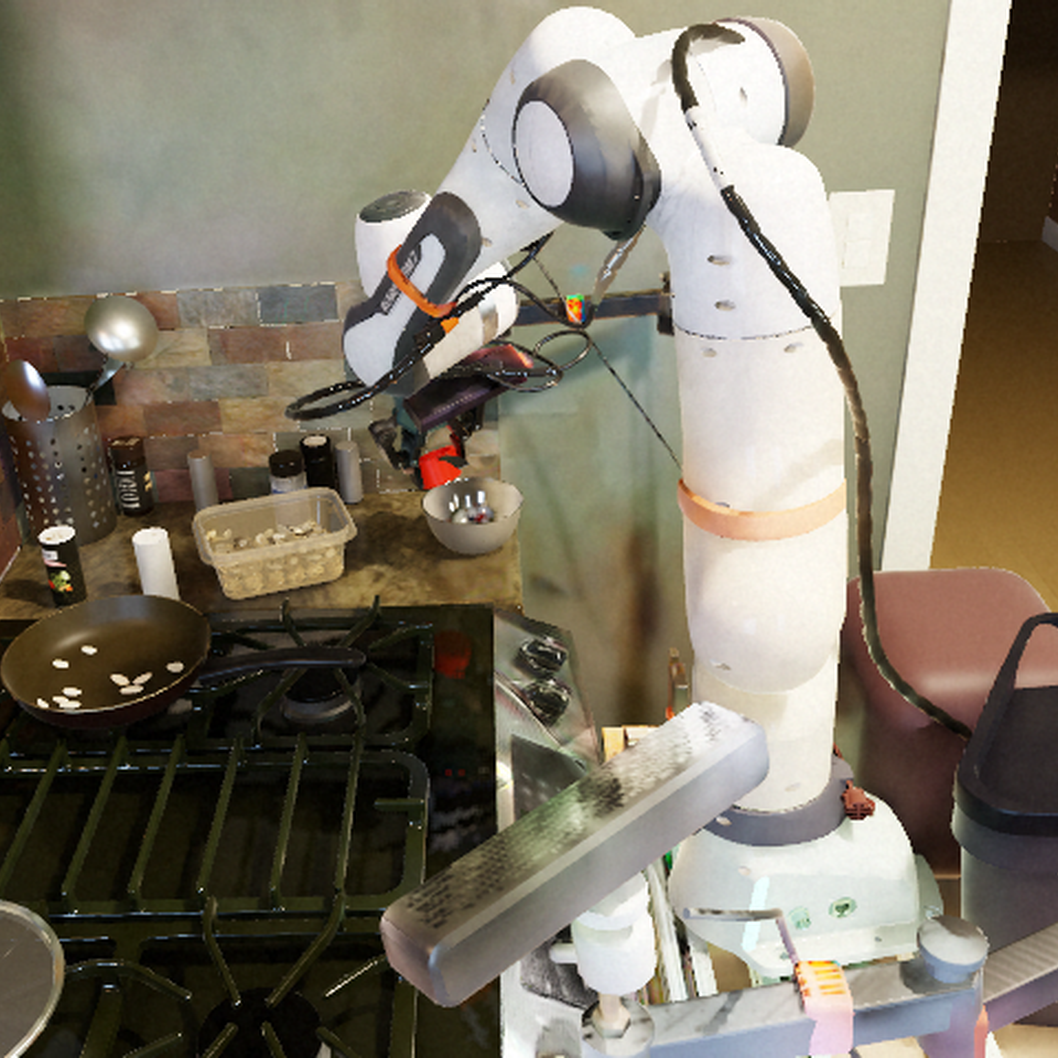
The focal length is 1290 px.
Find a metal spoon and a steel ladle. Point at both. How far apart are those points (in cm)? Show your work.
Metal spoon: pixel (25, 393), depth ≈ 153.0 cm
Steel ladle: pixel (128, 320), depth ≈ 153.9 cm
Offset across the image ≈ 14.9 cm
Depth offset = 153.9 − 153.0 = 0.9 cm
Total distance = √(offset across the image² + depth offset²) = √(14.9² + 0.9²) = 14.9 cm
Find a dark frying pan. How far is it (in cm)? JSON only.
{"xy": [150, 620], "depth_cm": 133.5}
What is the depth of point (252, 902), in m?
1.032
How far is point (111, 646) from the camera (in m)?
1.321
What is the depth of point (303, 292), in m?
1.599
